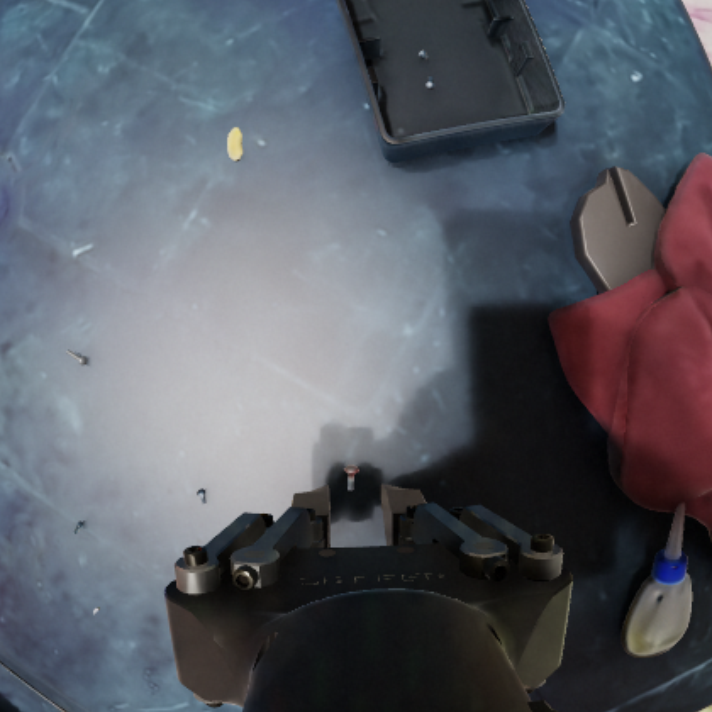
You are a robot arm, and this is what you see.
How far from the camera would you say the maroon rag at (677, 433) is? The maroon rag at (677, 433) lies at roughly 18.2 centimetres from the camera.
Give the depth of point (312, 526) relative to the camera. The distance between the camera and point (312, 526) comes out to 15.6 centimetres.
Estimate how far from the lens the small bottle at (658, 631) is. The small bottle at (658, 631) has a depth from the camera of 20.4 centimetres.
Camera-to-point (704, 263) range? From the lens, point (704, 263) is about 18.2 centimetres away.
